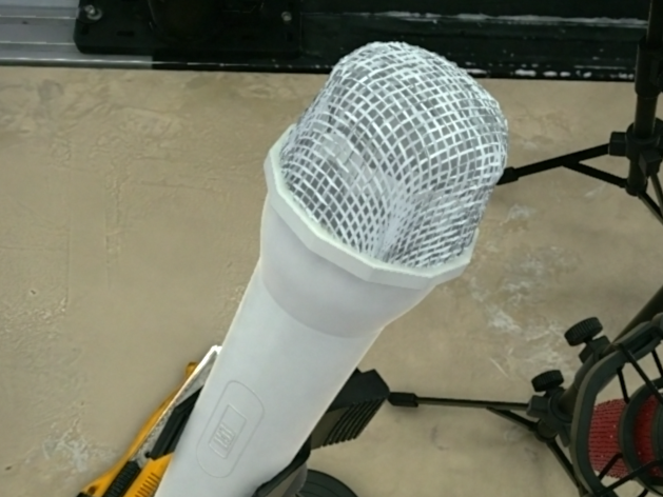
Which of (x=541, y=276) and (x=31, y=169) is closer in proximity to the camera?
(x=541, y=276)

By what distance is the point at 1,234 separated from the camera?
657mm

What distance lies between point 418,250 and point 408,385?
0.447 metres

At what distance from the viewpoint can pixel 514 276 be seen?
2.101ft

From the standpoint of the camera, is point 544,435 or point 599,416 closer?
point 599,416

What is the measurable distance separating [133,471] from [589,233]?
401mm

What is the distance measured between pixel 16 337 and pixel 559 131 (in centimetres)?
47.7

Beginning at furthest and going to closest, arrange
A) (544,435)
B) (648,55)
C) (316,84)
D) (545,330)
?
(316,84), (545,330), (544,435), (648,55)

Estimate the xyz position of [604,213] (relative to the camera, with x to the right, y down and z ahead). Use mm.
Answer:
(230, -30, 669)

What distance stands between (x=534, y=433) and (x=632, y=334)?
11.23 inches

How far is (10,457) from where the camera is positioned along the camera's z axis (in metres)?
0.571

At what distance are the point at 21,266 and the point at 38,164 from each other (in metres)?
0.095

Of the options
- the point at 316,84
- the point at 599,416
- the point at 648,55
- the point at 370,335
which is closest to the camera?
the point at 370,335

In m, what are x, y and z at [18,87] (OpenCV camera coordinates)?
(-0.269, -0.138, 0.726)

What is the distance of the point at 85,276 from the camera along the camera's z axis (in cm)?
63.9

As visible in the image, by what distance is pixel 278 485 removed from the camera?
0.761 feet

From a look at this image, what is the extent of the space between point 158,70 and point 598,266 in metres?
0.421

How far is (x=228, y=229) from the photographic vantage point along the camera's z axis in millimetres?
660

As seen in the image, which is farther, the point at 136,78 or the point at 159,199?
the point at 136,78

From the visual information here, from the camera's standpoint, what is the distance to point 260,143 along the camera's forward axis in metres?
0.700

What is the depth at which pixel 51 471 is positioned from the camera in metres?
0.567

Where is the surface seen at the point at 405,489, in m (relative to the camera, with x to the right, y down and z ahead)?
(0.052, 0.171, 0.559)

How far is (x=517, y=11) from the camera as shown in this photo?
0.767m
